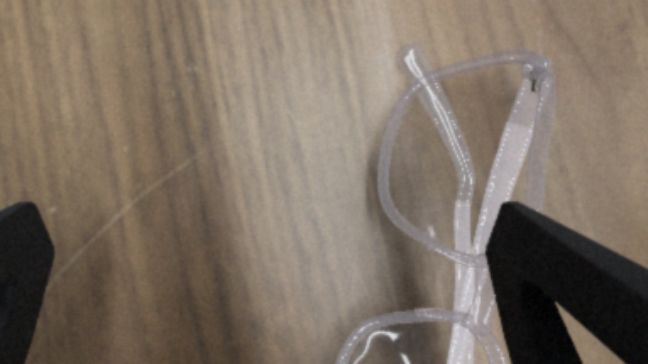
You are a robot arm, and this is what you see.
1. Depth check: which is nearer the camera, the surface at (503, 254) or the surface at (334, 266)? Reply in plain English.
Of the surface at (503, 254) and the surface at (334, 266), the lower depth value goes to the surface at (503, 254).
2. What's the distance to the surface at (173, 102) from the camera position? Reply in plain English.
The surface at (173, 102) sits 15.4 centimeters from the camera.
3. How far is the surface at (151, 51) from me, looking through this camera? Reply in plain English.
The surface at (151, 51) sits 15.5 centimeters from the camera.
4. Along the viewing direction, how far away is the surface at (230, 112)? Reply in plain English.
The z-distance from the camera to the surface at (230, 112) is 15.5 centimeters.
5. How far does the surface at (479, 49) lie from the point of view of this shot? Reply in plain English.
The camera sees the surface at (479, 49) at a depth of 16.2 centimeters.
